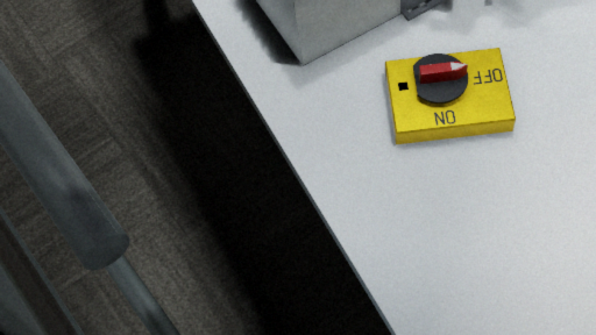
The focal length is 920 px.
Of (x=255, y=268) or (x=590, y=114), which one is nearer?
(x=590, y=114)

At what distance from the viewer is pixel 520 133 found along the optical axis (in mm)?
1137

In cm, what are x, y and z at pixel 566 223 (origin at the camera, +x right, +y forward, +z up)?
(31.3, 107.6, -6.6)

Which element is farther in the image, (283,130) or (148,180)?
(148,180)

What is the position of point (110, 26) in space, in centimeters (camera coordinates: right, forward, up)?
(-45.2, 221.9, 34.0)

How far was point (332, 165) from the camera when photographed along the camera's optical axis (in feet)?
3.74

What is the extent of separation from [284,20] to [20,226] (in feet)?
3.43

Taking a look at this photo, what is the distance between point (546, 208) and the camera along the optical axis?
42.81 inches

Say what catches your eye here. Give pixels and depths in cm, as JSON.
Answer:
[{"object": "switch box", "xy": [439, 88], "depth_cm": 112.9}]

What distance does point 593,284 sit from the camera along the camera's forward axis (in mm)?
1039

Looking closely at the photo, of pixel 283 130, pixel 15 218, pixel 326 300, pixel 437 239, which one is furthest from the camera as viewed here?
pixel 15 218

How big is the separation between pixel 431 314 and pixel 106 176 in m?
1.15

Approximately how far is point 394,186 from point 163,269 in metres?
0.91

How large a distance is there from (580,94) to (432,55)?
0.19 m

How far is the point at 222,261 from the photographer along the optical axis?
75.11 inches

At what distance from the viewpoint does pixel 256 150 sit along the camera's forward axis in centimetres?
202.3

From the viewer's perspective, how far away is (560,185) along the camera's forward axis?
1.10m

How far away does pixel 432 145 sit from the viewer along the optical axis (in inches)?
44.88
